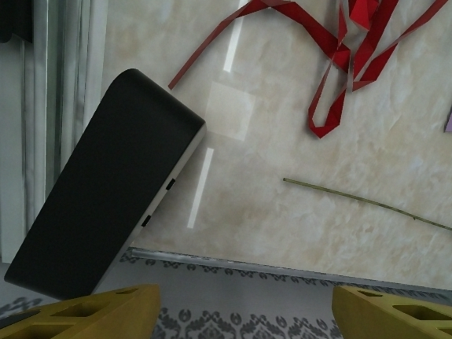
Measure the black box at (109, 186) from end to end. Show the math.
Real size ≈ 12.8 cm
Endpoints: (42, 294), (168, 92)
Size in the image = √((168 − 42)² + (294 − 92)²) = 238 px
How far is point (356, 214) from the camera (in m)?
0.25
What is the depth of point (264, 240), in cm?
23.5
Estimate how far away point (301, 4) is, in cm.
17.0
